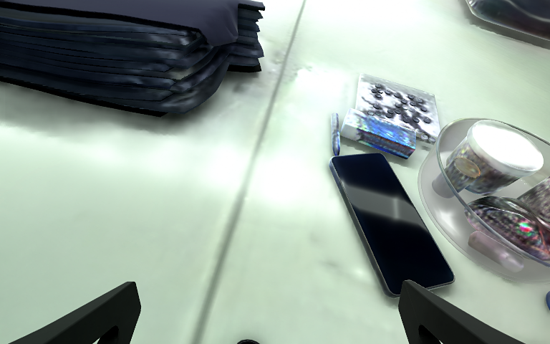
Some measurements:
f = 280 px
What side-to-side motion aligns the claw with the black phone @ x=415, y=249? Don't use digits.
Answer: One hundred forty-one millimetres to the right
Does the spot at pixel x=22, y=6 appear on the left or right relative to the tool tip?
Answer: Left
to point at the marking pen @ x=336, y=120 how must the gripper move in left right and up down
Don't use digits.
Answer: Eighty-three millimetres to the right, twelve millimetres up
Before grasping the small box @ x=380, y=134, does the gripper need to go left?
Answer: No
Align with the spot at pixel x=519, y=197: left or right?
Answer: Right
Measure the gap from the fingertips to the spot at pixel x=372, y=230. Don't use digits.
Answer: Two hundred three millimetres
